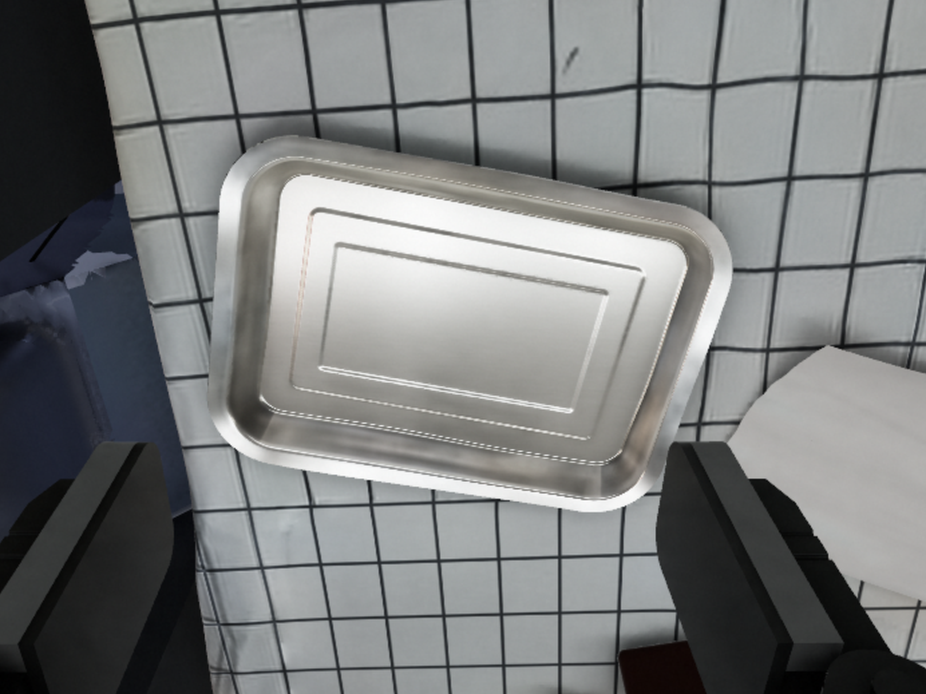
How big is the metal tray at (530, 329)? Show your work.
Real size ≈ 25.5 cm
Edges: (214, 287), (699, 370)
Size in the image = √((699 − 214)² + (370 − 287)²) = 492 px
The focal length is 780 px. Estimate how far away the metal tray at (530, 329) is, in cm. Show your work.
Depth = focal length × real size ÷ size in the image = 780 × 25.5 ÷ 492 = 40.4 cm
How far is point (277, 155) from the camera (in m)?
0.37
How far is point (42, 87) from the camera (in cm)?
49.1
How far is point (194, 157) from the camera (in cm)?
38.9
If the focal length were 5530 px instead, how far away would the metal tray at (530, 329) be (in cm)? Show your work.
Depth = focal length × real size ÷ size in the image = 5530 × 25.5 ÷ 492 = 286.6 cm
